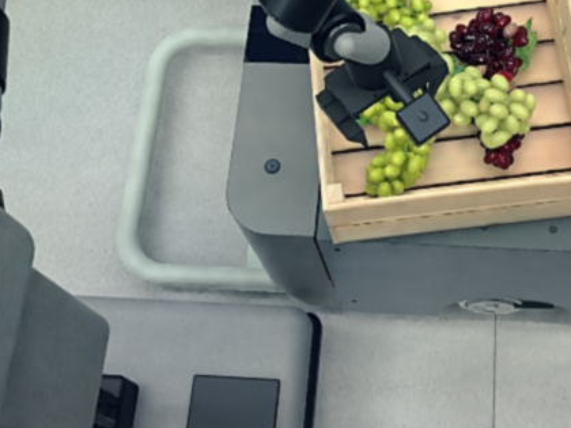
Weighing pixel (292, 404) against pixel (83, 165) for camera distance, the nearer is pixel (292, 404).
Pixel (53, 189) sits 6.3 ft from the camera.
The camera's distance to pixel (215, 3) is greater than its distance to pixel (528, 417) by 1.4 ft.
Relative to the camera, pixel (246, 19) sits at a depth of 6.6 ft.
The distance between the lens and pixel (223, 337) is 5.1 ft.
